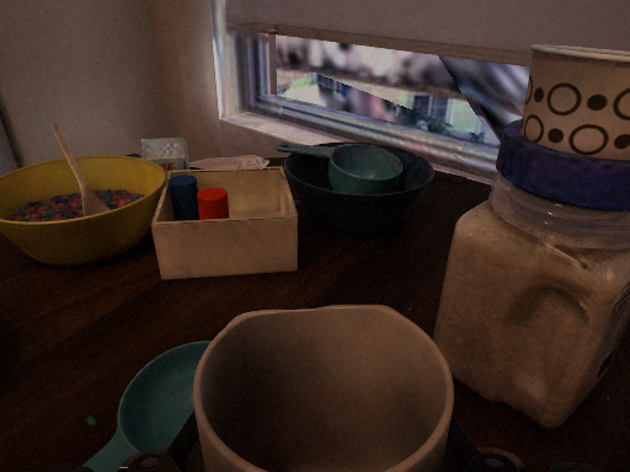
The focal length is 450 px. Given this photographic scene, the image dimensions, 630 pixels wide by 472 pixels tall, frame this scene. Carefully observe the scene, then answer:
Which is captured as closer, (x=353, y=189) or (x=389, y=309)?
(x=389, y=309)

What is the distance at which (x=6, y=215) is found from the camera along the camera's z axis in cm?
46.2

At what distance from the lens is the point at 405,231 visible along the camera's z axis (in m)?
0.524

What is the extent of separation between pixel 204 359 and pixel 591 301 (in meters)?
0.206

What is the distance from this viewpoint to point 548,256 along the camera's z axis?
0.246 metres

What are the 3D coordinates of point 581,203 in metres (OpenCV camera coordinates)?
(0.141, -0.017, 0.237)

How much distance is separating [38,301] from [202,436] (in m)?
0.350

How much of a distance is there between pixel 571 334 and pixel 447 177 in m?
0.436

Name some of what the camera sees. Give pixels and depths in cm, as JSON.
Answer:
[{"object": "teal scoop", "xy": [361, 175], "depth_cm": 60.3}, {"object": "wooden box", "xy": [191, 251], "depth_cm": 41.8}, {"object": "yellow bowl", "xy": [122, 223], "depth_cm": 42.8}, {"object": "blue ring", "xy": [576, 187], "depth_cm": 23.5}, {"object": "clear jar", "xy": [569, 312], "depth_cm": 25.8}]

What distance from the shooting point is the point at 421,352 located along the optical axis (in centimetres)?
15.4

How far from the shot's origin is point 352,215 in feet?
1.566

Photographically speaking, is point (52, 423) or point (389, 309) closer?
point (389, 309)

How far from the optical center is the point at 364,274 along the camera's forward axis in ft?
1.460

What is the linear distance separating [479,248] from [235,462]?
21.0 cm

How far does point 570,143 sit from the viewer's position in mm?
237

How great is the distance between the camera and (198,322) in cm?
37.8

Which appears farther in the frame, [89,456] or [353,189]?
[353,189]

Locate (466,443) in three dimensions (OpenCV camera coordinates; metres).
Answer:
(0.045, 0.062, 0.134)
